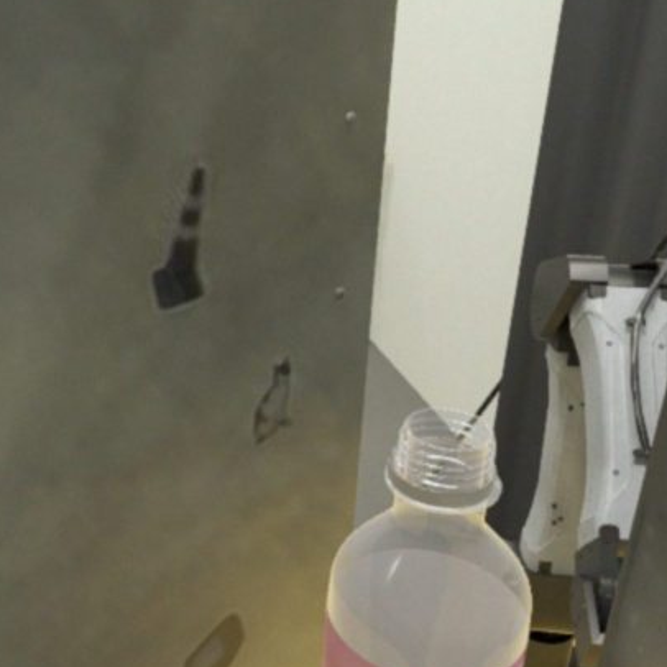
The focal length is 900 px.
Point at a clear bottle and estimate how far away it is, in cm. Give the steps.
Location: (391, 636)
Opposite edges: (325, 623), (528, 636)
Span in the image = sqrt((528 - 325)**2 + (636 - 623)**2) = 203 px
True span ~ 5.9 cm
Distance from the camera = focal length * true span / span in the image = 900 * 5.9 / 203 = 26.2 cm
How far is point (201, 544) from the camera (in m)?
0.468
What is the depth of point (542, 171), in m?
1.907
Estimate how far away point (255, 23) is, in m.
0.381
